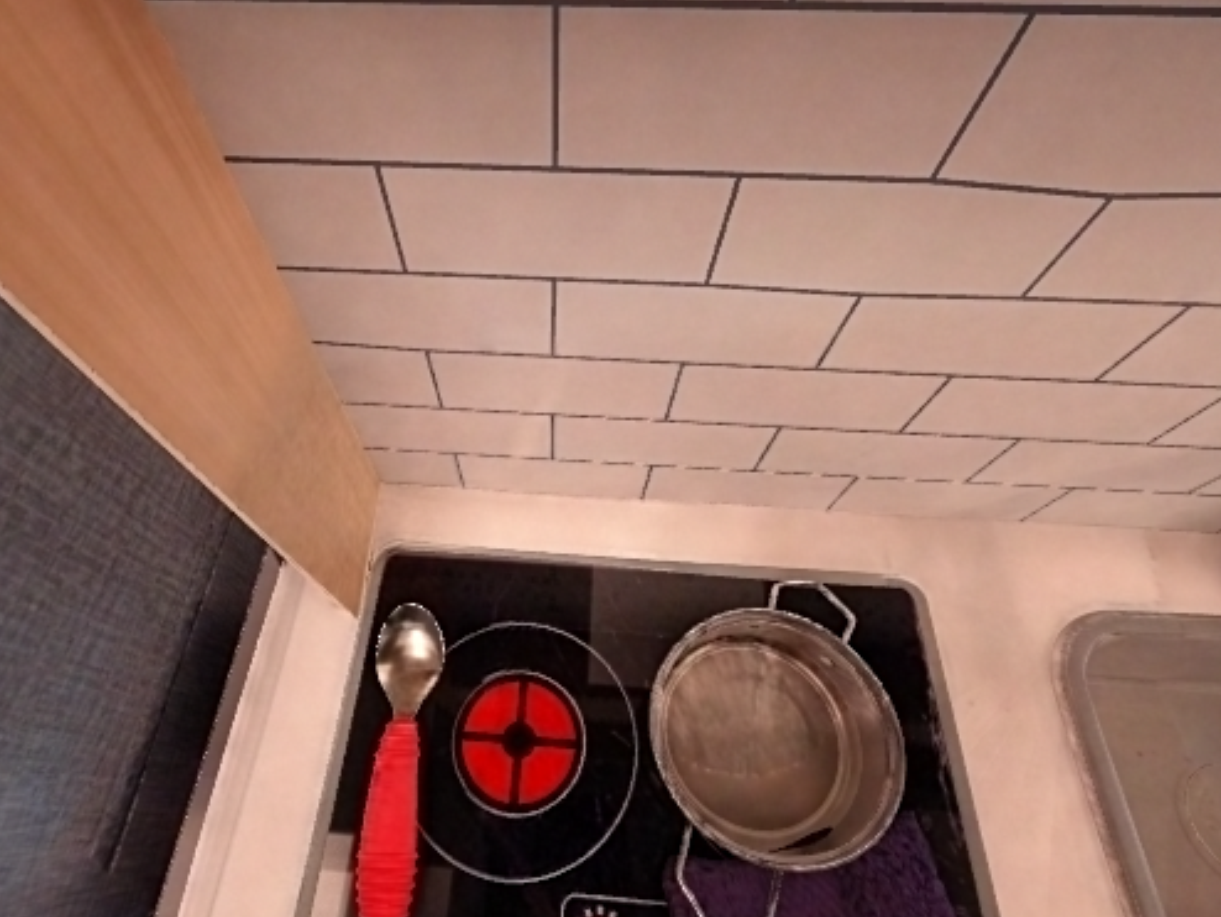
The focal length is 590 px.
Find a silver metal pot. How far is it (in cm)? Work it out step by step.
Pixel: (829, 745)
Endpoints: (674, 800), (892, 706)
Apparent size = sqrt((892 - 674)^2 + (800 - 706)^2) = 237 px
Physical size ≈ 9.7 cm
Distance from the camera = focal length * physical size / apparent size = 590 * 9.7 / 237 = 24.1 cm
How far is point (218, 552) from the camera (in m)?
0.39
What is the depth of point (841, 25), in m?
0.13
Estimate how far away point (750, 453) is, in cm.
27.5
